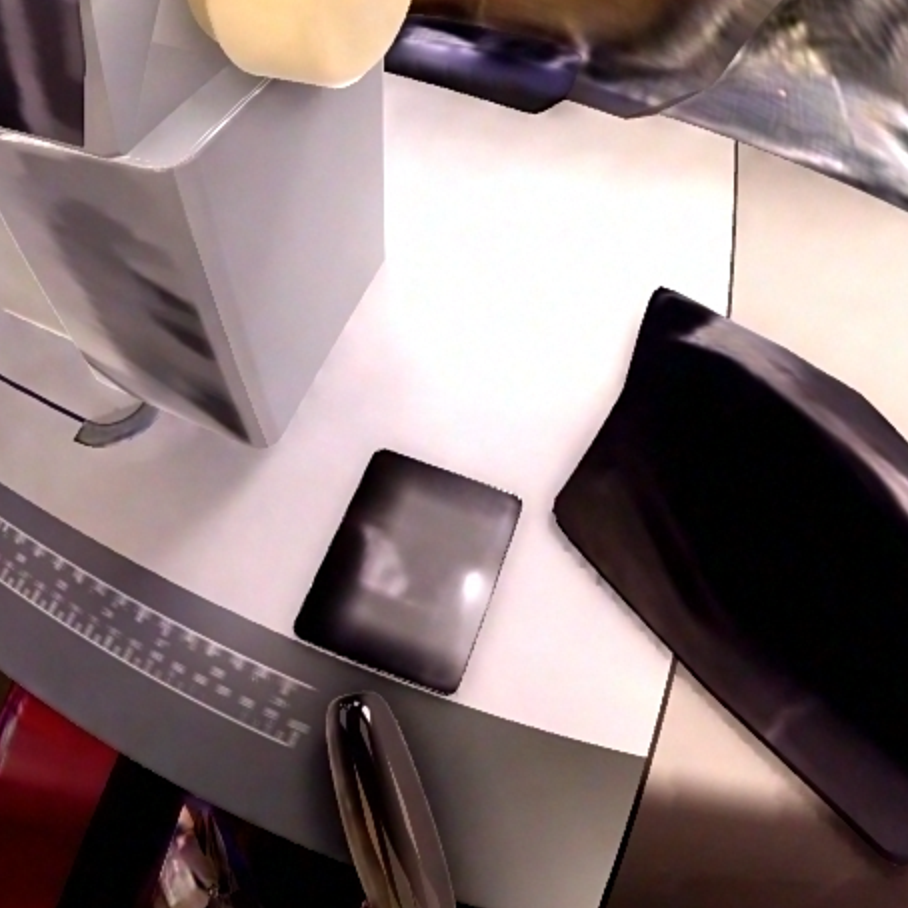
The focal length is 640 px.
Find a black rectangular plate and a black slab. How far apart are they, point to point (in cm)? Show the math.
Black rectangular plate: at (413, 605), depth ~ 22.6 cm
Black slab: at (735, 479), depth ~ 24.0 cm
Difference across the image ~ 13.5 cm
Depth difference = 24.0 - 22.6 = 1.4 cm
Straight-line distance = sqrt(difference across the image**2 + depth difference**2) = sqrt(13.5**2 + 1.4**2) = 13.6 cm
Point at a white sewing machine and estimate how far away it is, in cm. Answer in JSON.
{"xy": [97, 139], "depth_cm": 13.5}
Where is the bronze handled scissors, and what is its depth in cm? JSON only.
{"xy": [225, 901], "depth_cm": 35.0}
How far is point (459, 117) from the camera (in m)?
0.405
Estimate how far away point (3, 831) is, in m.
0.281
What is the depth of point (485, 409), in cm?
27.9
